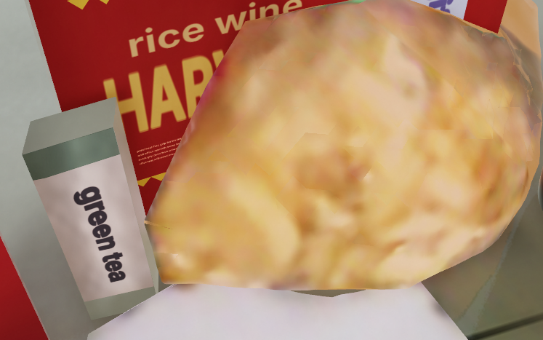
the golden-yellow bag at pixel x=422, y=163 z distance from camera (millimetres): 308
depth to the green tea pack at pixel x=123, y=275 (millimetres): 342
viewer distance to pixel x=181, y=197 (millimetres): 285
the golden-yellow bag at pixel x=422, y=163–pixel x=122, y=263 distance (millimetres): 172
